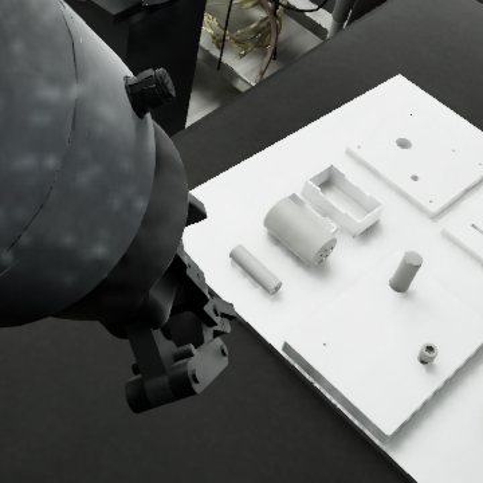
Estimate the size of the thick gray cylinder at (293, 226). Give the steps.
Physical size ≈ 6.5 cm
Opposite edges: (271, 208), (328, 256)
Apparent size = √((328 − 271)² + (256 − 208)²) = 75 px
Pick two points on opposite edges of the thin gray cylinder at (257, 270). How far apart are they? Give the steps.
Physical size ≈ 5.2 cm
Opposite edges: (232, 248), (278, 290)
Apparent size = √((278 − 232)² + (290 − 248)²) = 62 px
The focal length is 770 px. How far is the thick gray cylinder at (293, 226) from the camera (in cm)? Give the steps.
Distance from the camera = focal length × physical size ÷ apparent size = 770 × 6.5 ÷ 75 = 66.7 cm
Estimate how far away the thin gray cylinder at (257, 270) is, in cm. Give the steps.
Distance from the camera = focal length × physical size ÷ apparent size = 770 × 5.2 ÷ 62 = 64.6 cm
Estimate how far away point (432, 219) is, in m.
0.72
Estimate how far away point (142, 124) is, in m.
0.20
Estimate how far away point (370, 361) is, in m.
0.59
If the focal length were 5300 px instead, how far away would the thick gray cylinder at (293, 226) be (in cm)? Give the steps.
Distance from the camera = focal length × physical size ÷ apparent size = 5300 × 6.5 ÷ 75 = 459.3 cm
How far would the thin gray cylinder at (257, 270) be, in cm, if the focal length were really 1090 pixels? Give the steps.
Distance from the camera = focal length × physical size ÷ apparent size = 1090 × 5.2 ÷ 62 = 91.4 cm
